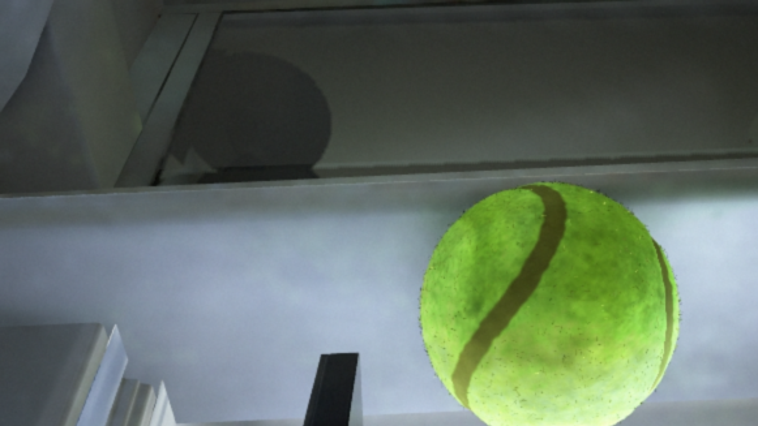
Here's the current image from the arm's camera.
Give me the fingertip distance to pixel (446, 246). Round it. roughly 0.04 metres
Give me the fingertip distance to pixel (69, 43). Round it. roughly 0.21 metres
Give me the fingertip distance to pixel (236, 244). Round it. roughly 0.10 metres
